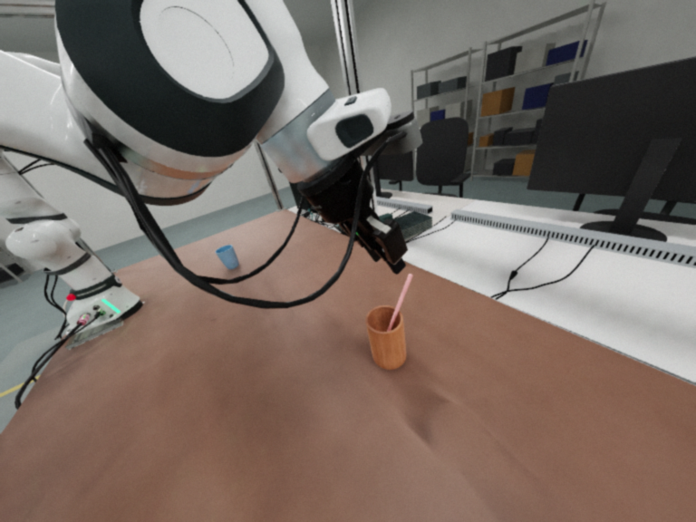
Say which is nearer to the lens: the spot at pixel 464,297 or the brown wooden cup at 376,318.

The brown wooden cup at 376,318.

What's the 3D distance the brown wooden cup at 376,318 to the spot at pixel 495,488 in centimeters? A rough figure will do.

32 cm.

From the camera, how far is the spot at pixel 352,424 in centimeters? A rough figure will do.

43 cm.

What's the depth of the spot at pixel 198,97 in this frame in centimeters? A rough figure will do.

11 cm.

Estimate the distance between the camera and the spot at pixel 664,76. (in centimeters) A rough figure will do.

58 cm.

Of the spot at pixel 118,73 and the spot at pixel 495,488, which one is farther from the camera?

The spot at pixel 495,488.

